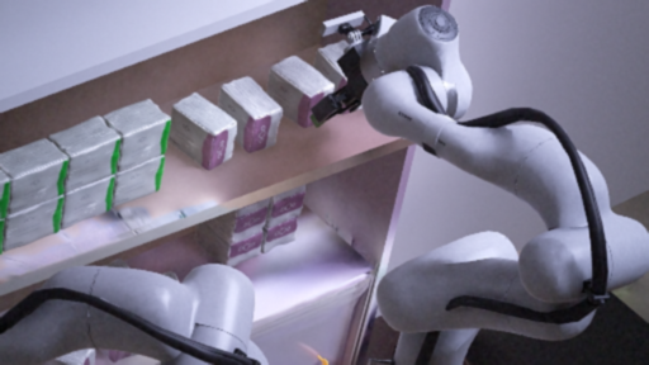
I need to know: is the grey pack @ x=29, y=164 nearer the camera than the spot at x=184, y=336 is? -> No.
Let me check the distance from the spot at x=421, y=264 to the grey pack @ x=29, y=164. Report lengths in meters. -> 0.63 meters.
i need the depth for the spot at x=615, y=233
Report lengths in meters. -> 3.85 meters.
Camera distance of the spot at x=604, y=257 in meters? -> 3.76 meters.
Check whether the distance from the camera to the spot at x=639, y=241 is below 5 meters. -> Yes.
